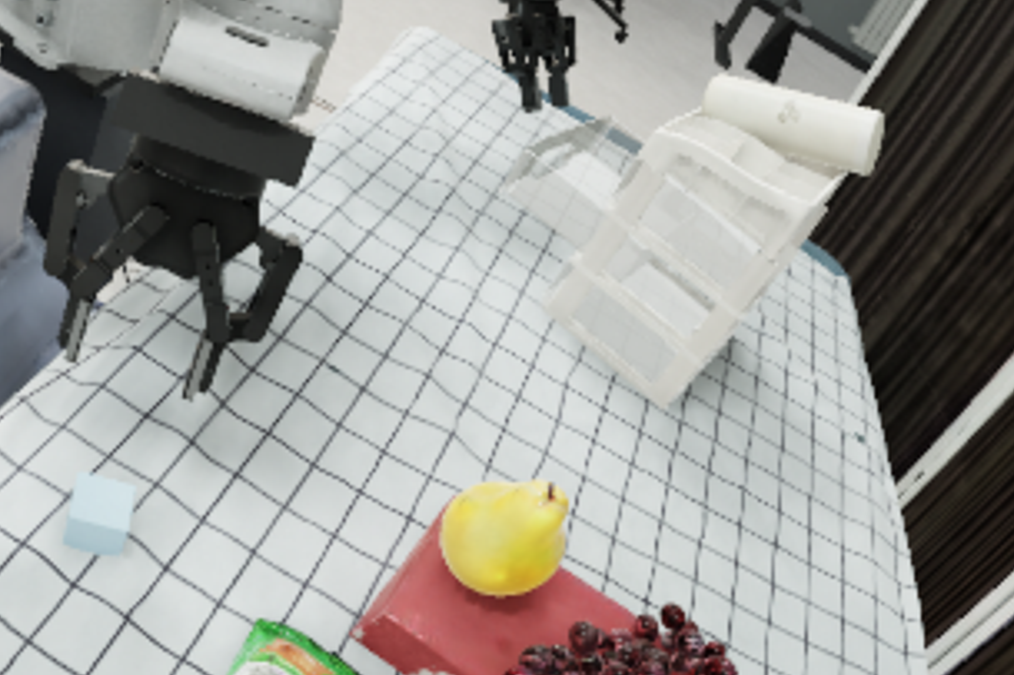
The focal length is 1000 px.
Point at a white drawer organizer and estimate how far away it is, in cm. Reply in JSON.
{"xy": [639, 274], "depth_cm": 108.3}
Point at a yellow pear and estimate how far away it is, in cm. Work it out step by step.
Pixel: (500, 523)
Edges: (443, 537), (564, 537)
Span in the image = 564 - 443 = 121 px
Physical span ≈ 7.2 cm
Depth = focal length × physical span / span in the image = 1000 × 7.2 / 121 = 59.5 cm
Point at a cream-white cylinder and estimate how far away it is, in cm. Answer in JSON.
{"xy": [786, 124], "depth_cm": 90.0}
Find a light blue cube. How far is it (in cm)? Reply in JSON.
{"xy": [111, 510], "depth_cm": 54.5}
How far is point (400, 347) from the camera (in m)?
0.82
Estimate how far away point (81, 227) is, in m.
1.03
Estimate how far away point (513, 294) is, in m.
0.96
